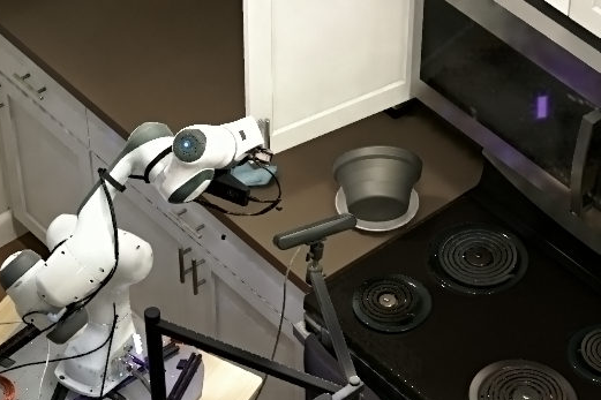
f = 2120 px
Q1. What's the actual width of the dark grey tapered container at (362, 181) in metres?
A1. 0.19

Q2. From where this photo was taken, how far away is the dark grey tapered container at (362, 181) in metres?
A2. 5.00

